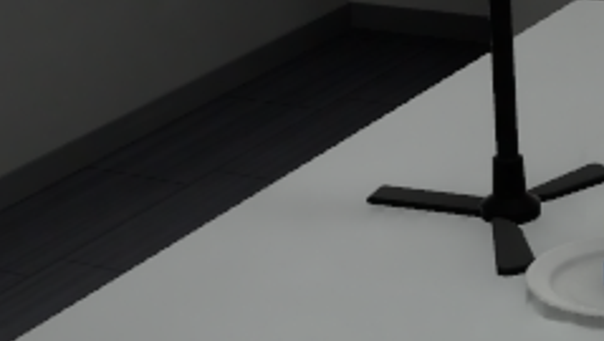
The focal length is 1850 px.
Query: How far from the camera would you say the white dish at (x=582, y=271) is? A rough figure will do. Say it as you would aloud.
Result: five feet
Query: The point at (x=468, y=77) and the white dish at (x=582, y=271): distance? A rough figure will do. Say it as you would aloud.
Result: two feet
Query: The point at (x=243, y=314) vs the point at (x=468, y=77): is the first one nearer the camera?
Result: yes
